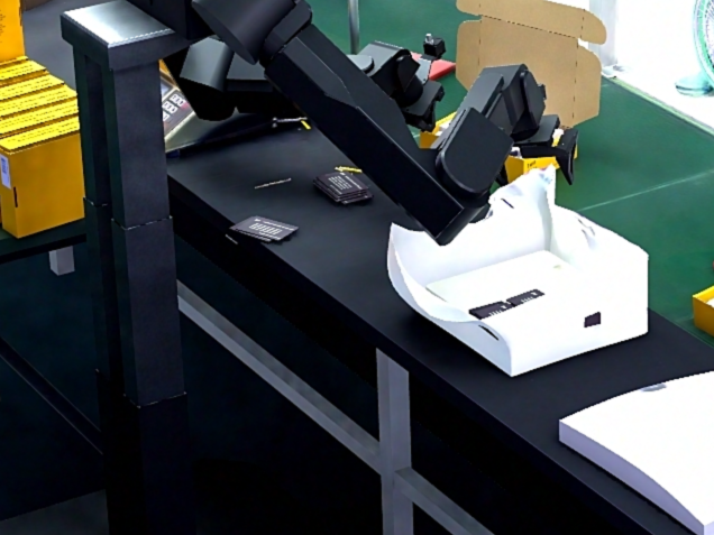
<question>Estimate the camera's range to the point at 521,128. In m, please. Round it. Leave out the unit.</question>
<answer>3.9</answer>
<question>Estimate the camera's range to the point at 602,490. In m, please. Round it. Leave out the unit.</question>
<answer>3.4</answer>
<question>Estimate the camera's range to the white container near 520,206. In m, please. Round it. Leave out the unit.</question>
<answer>3.9</answer>
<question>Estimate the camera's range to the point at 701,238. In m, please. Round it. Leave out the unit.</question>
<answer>4.1</answer>
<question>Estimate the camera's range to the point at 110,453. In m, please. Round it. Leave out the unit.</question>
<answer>4.1</answer>
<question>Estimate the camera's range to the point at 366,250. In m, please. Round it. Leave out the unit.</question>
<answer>4.1</answer>
